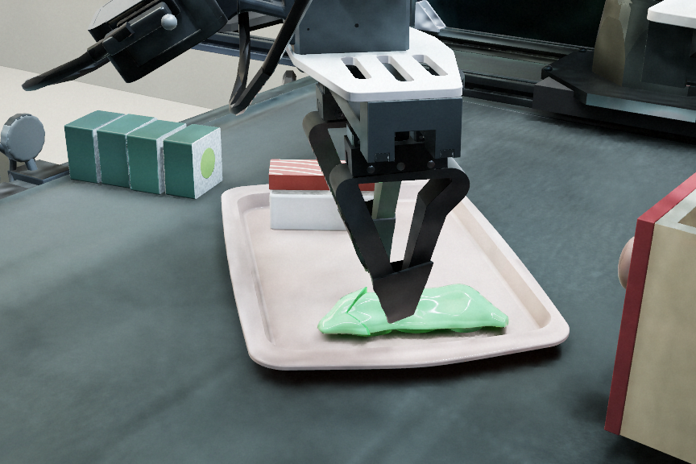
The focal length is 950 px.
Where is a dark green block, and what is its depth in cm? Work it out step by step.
Position in the image: (82, 146)
Edges: (73, 179), (98, 110)
Size in pixels = sqrt((98 - 73)**2 + (179 - 110)**2) = 73 px
Real size ~ 5.0 cm
Distance = focal length * real size / size in pixels = 950 * 5.0 / 73 = 65.1 cm
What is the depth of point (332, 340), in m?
0.44
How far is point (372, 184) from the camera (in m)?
0.55
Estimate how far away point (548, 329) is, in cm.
43.5
